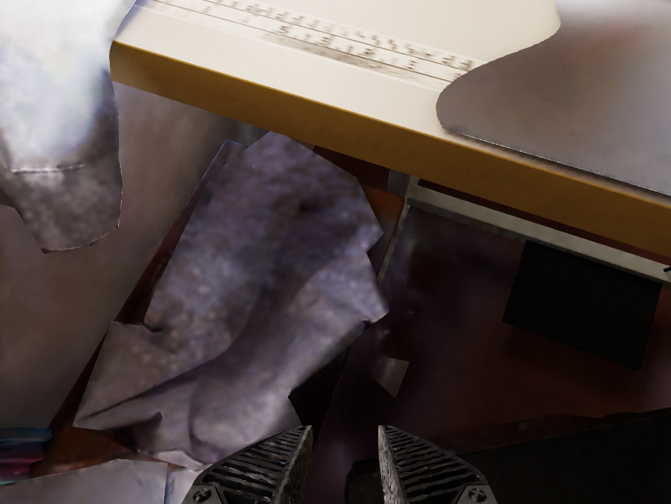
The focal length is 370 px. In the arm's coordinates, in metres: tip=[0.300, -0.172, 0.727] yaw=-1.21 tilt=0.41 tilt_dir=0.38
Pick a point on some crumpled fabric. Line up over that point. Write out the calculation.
Crumpled fabric: at (188, 403)
Going straight down, the gripper lands at: (356, 399)
Gap right in the picture ≈ -0.189 m
Gap up in the picture ≈ 0.004 m
Picture right, in the arm's axes = (cos(yaw), sin(yaw)) = (cos(-1.21), sin(-1.21)) = (0.353, -0.936)
Picture up, in the arm's axes = (-sin(yaw), cos(yaw)) = (0.936, 0.353)
Move = gap right × picture right + gap up × picture up = -0.189 × (0.353, -0.936) + 0.004 × (0.936, 0.353) = (-0.063, 0.178) m
New position = tip + move = (0.300, -0.172) + (-0.063, 0.178) = (0.237, 0.006) m
Length of the move = √((-0.063)² + 0.178²) = 0.189 m
Lined up before the move (within 0.02 m)? 0.189 ≥ 0.02, so no
